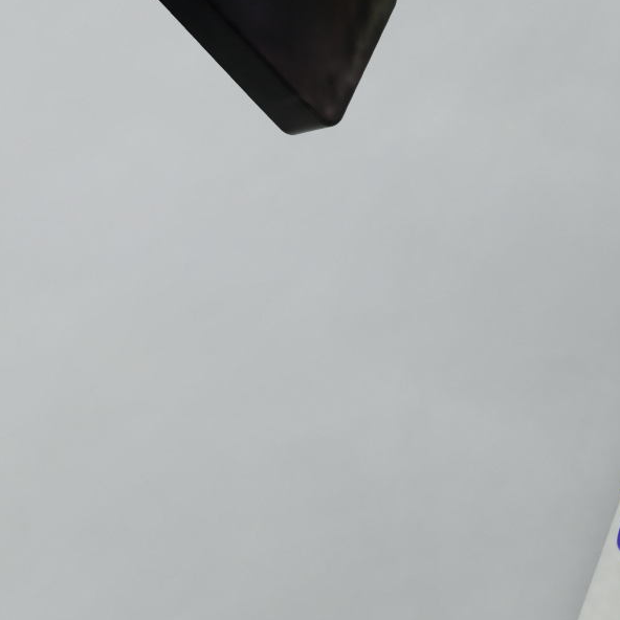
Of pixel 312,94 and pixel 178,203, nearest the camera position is pixel 312,94.
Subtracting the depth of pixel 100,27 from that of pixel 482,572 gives -14.9 cm.
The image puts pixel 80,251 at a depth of 62.6 cm.
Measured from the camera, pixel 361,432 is 55.1 cm away.
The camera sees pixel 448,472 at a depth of 53.3 cm.
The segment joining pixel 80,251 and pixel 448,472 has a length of 10.8 cm.
